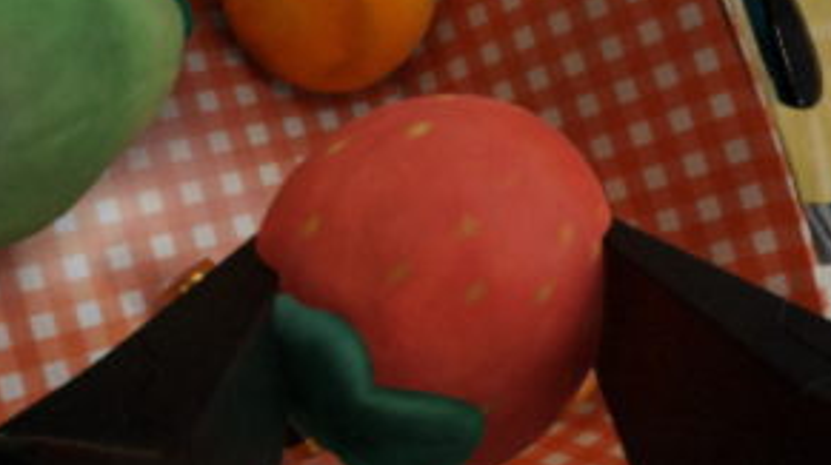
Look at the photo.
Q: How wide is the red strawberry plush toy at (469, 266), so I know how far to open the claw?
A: Approximately 4.7 cm.
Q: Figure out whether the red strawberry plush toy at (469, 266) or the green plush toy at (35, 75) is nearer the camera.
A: The red strawberry plush toy.
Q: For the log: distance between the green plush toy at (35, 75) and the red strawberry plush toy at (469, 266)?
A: Approximately 7.9 cm.
